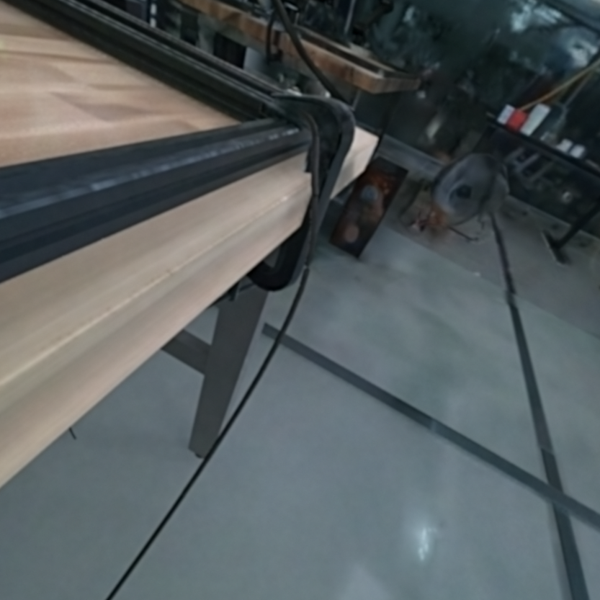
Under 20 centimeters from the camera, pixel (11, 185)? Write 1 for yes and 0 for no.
1
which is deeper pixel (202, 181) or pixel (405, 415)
pixel (405, 415)
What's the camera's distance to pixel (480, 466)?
roughly 118.2 centimeters
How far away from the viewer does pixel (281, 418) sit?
roughly 105.3 centimeters
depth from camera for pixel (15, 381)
roughly 7.0 centimeters
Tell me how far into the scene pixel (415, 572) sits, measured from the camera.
roughly 83.7 centimeters
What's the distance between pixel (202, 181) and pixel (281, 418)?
roughly 101.0 centimeters
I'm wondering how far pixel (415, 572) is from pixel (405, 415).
roughly 51.0 centimeters
